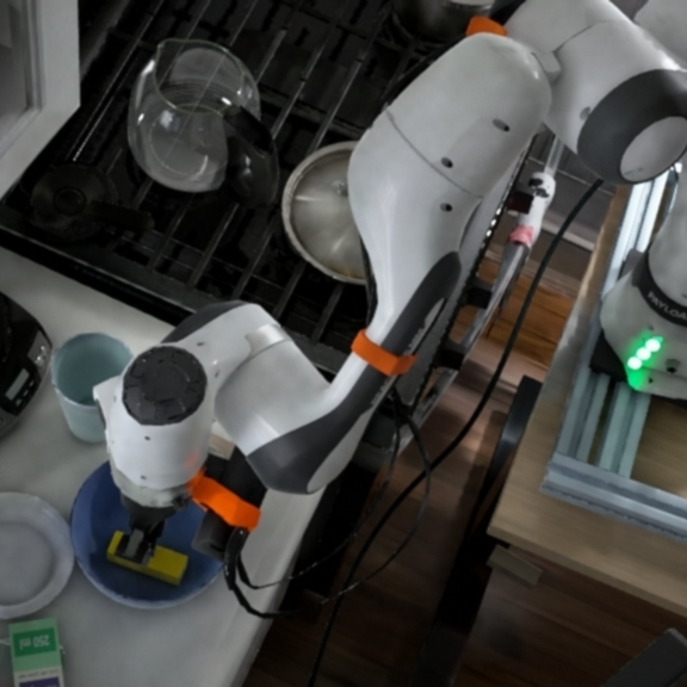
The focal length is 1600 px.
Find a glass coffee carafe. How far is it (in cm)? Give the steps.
Position in the image: (218, 96)
Opposite edges: (130, 99), (272, 136)
Size in pixels = √((272 - 130)² + (136 - 99)²) = 147 px
True size ≈ 17.2 cm
Depth = focal length · true size / size in pixels = 1600 · 17.2 / 147 = 187.2 cm
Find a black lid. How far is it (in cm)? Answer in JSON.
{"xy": [79, 195], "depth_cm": 183.7}
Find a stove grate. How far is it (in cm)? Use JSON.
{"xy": [372, 33], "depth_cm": 201.5}
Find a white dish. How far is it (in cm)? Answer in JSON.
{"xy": [26, 548], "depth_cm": 168.5}
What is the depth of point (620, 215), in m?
2.025
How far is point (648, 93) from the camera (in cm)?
127.5
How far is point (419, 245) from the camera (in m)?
1.306
